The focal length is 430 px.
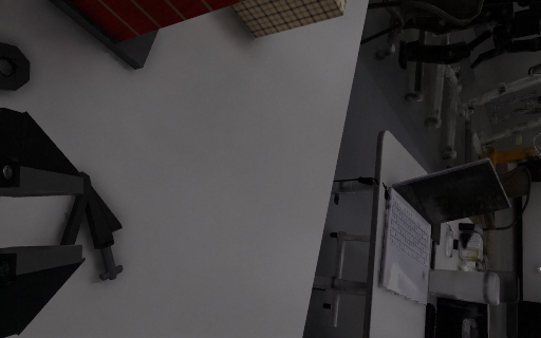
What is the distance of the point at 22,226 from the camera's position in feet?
0.82

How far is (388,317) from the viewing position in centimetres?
102.9

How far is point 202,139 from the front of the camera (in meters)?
0.38

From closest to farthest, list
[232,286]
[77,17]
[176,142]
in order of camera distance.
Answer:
1. [77,17]
2. [176,142]
3. [232,286]

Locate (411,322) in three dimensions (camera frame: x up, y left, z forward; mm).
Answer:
(-420, -385, 1169)

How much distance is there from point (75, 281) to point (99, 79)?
137mm

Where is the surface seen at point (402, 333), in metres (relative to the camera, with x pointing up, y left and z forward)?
(-0.423, -0.339, 1.103)

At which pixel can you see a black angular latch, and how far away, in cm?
(103, 214), 28.6 cm

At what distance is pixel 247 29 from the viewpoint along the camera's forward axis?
0.44 m

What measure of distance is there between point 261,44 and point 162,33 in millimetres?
140

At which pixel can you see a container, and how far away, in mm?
(467, 239), 1663 mm

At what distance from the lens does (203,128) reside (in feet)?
1.25

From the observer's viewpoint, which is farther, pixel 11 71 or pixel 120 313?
pixel 120 313

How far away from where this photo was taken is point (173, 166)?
13.78 inches

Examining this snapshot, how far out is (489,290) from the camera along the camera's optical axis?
121.7 centimetres

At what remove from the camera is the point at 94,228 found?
0.28 m

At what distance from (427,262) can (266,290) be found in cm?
95.3

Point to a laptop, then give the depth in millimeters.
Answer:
(407, 251), 1121 millimeters

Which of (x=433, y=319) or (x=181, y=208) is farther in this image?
(x=433, y=319)

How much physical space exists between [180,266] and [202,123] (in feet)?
0.41
